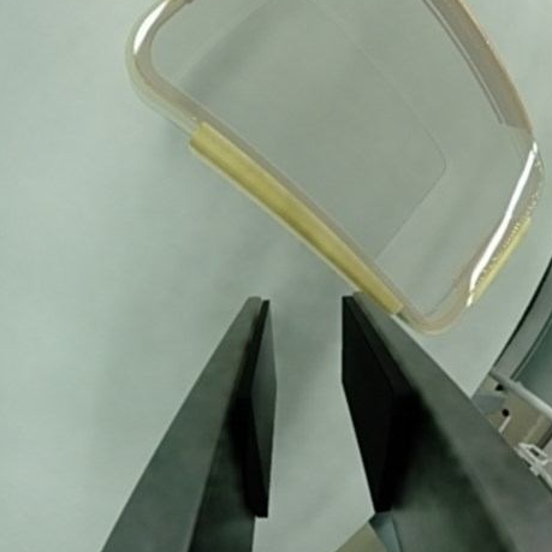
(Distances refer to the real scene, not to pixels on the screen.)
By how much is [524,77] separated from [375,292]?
11.24 inches

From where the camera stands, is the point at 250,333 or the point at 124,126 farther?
the point at 124,126

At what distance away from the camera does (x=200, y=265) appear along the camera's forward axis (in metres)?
0.187

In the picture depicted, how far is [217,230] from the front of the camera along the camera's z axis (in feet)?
0.603

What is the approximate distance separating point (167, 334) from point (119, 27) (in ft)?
0.606

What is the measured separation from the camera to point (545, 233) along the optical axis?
283 millimetres

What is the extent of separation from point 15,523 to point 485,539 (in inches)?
16.35

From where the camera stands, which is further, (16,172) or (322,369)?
(322,369)

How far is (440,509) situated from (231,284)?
0.177 meters

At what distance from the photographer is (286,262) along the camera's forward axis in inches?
8.01

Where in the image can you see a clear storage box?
(295, 84)

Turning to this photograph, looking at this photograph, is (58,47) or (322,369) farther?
(322,369)

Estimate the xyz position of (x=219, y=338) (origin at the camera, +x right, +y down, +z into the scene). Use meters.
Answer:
(-0.037, 0.040, 0.206)

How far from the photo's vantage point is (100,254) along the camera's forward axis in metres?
0.166

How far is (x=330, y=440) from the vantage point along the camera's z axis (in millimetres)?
276

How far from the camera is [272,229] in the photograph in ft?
0.635

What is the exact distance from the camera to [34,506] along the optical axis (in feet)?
0.647

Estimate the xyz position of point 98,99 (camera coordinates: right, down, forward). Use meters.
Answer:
(-0.092, -0.096, 0.139)
